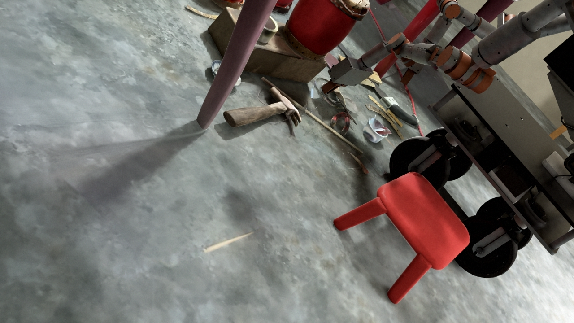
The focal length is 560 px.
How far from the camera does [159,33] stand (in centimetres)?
149.8

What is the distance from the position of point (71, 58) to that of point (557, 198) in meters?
1.25

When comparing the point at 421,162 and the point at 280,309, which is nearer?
the point at 280,309

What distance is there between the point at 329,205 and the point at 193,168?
41.3cm

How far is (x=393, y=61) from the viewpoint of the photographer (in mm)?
2225

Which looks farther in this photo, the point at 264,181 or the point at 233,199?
the point at 264,181

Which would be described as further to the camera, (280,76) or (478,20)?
(478,20)

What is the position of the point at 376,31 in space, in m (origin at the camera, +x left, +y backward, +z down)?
(-0.432, -2.670, -0.624)

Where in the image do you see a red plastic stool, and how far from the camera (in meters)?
(429, 237), 1.413 meters

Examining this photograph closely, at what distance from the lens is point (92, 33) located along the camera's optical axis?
1319 mm

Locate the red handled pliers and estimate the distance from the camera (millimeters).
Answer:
[335, 119], 1781 millimeters

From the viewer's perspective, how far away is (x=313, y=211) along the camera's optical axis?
1419 millimetres

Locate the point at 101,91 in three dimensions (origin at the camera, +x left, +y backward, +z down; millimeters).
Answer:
(406, -1212, -152)

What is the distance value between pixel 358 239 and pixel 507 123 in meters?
0.58

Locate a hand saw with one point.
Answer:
(410, 120)

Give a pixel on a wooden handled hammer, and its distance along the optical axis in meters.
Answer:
(240, 117), 1.399 meters

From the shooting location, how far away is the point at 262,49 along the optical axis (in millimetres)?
1582

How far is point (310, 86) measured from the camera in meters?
1.86

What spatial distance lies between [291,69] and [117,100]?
0.66 meters

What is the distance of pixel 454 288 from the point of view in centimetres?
160.8

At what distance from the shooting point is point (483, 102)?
1598mm

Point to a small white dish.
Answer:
[376, 138]
